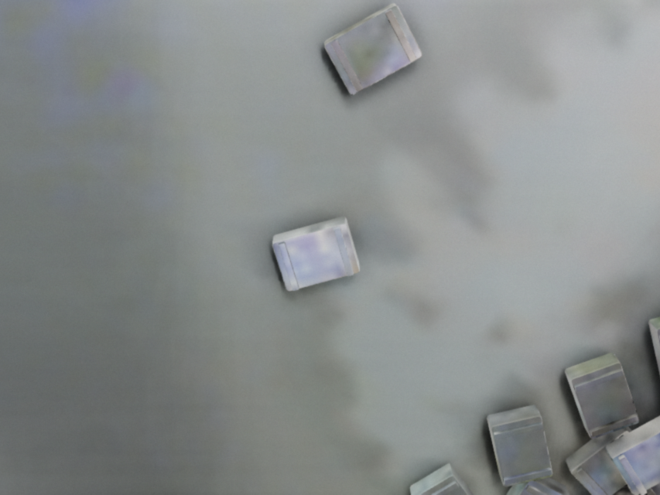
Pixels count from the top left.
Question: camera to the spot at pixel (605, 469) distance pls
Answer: The spot at pixel (605, 469) sits about 11.9 centimeters away.

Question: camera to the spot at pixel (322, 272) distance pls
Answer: The spot at pixel (322, 272) sits about 11.1 centimeters away.

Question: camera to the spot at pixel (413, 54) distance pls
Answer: The spot at pixel (413, 54) sits about 10.2 centimeters away.

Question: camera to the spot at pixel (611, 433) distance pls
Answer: The spot at pixel (611, 433) sits about 11.9 centimeters away.

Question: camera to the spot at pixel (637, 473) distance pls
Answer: The spot at pixel (637, 473) sits about 11.4 centimeters away.

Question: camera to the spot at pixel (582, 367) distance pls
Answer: The spot at pixel (582, 367) sits about 11.6 centimeters away.

